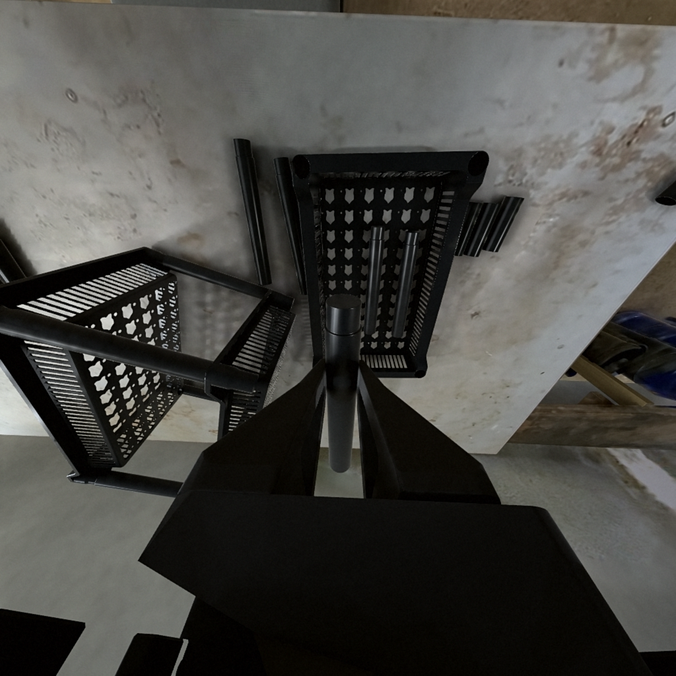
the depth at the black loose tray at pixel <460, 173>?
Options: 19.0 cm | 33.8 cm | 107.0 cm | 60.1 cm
19.0 cm
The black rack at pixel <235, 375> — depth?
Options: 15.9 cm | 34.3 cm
15.9 cm
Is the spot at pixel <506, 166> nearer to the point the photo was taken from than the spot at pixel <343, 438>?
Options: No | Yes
No
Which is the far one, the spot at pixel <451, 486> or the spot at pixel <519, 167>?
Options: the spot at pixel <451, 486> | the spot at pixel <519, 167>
the spot at pixel <519, 167>
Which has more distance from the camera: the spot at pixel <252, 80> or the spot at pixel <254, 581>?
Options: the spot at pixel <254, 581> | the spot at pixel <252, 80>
the spot at pixel <252, 80>
